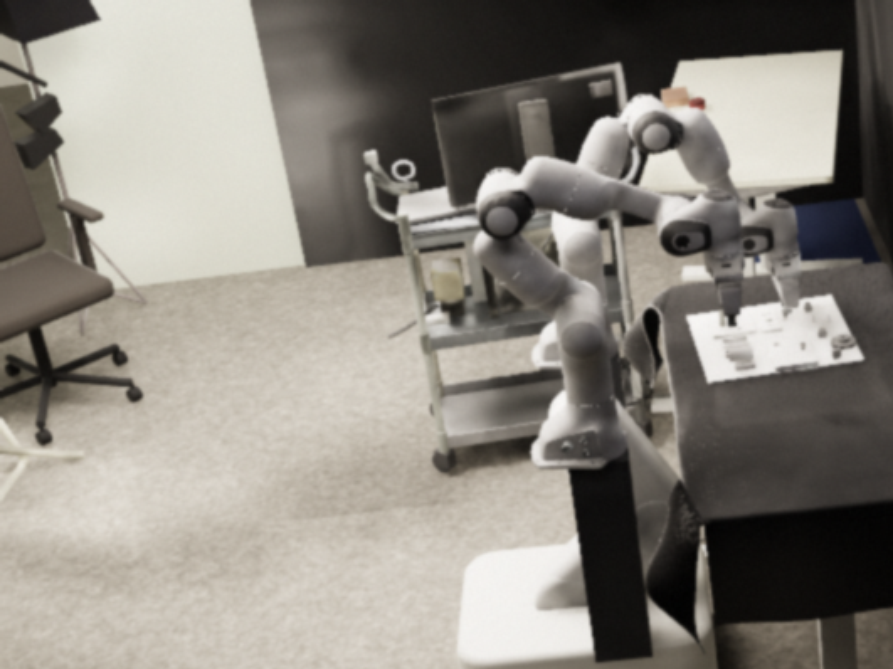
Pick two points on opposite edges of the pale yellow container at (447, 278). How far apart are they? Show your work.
Real span ≈ 13.6 cm
Edges: (445, 259), (450, 300)
Span in pixels = √((450 − 445)² + (300 − 259)²) = 41 px
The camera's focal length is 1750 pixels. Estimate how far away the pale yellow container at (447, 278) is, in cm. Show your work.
Depth = focal length × real span / span in pixels = 1750 × 13.6 / 41 = 580.5 cm
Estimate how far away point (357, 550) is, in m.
5.296
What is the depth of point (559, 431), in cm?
399.2
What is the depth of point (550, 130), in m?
5.150
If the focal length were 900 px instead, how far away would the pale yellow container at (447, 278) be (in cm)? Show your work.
Depth = focal length × real span / span in pixels = 900 × 13.6 / 41 = 298.5 cm
